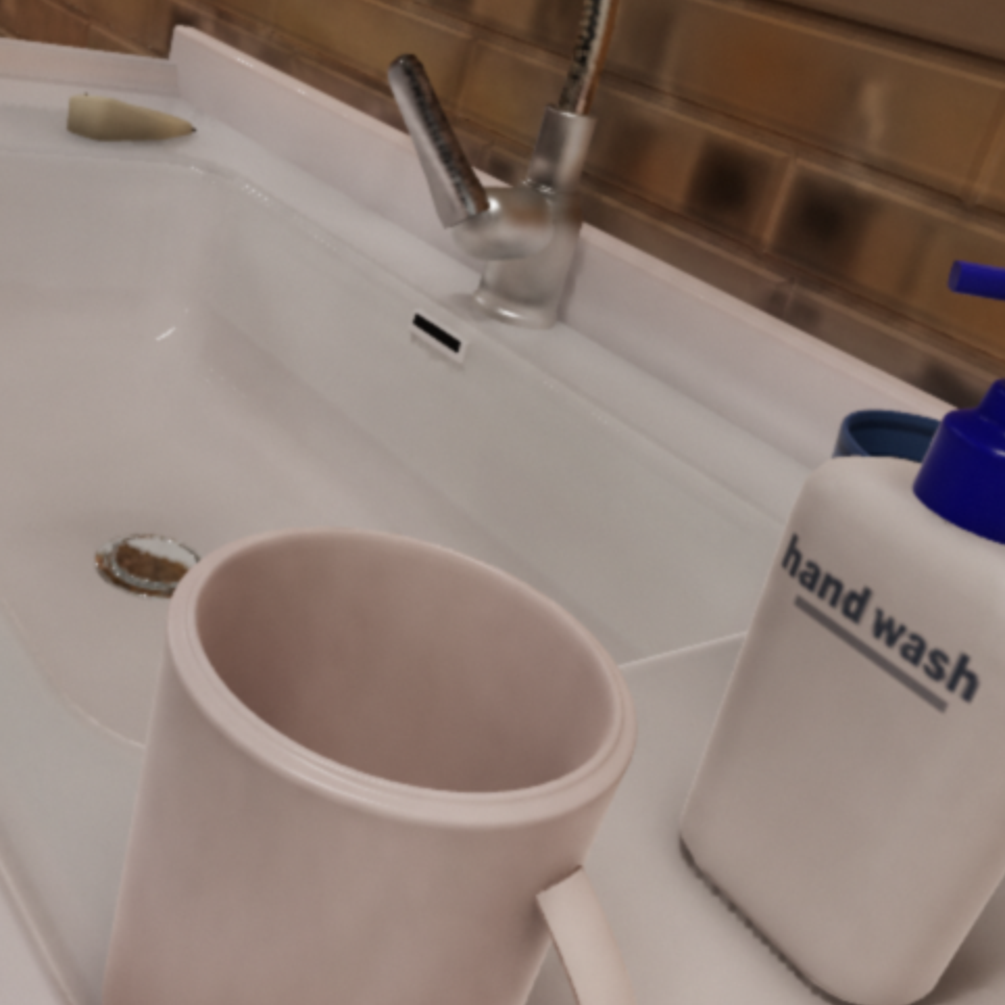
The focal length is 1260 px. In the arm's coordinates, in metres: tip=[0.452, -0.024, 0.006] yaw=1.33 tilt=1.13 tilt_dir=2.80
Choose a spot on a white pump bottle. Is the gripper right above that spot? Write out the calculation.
White pump bottle: pixel (866, 860)
Going straight down, the gripper lands: below the image
Gap right in the image ≈ 0.128 m
Gap up in the image ≈ 0.126 m
Image right, in the arm's axes = (cos(yaw), sin(yaw)) = (cos(1.33), sin(1.33)) = (0.238, 0.971)
Image up, in the arm's axes = (-sin(yaw), cos(yaw)) = (-0.971, 0.238)
Move = gap right × image right + gap up × image up = 0.128 × (0.238, 0.971) + 0.126 × (-0.971, 0.238) = (-0.092, 0.154) m
New position = tip + move = (0.452, -0.024) + (-0.092, 0.154) = (0.360, 0.130) m
Distance to move = √((-0.092)² + 0.154²) = 0.179 m
Lined up (within 0.02 m)? 0.179 ≥ 0.02, so no
